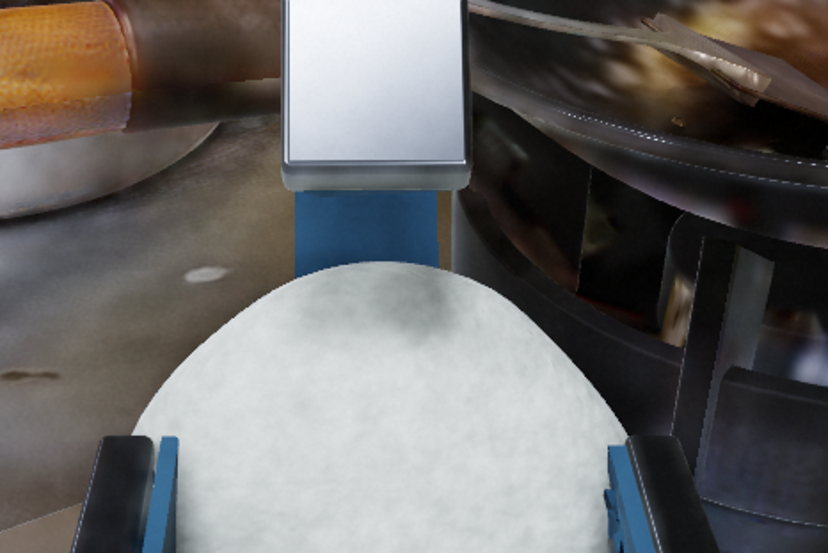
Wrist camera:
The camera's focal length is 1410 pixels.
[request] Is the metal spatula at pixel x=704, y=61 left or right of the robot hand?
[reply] Right.
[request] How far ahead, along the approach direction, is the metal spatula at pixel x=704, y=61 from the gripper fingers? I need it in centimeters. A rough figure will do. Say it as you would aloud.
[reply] Thirty-one centimetres.
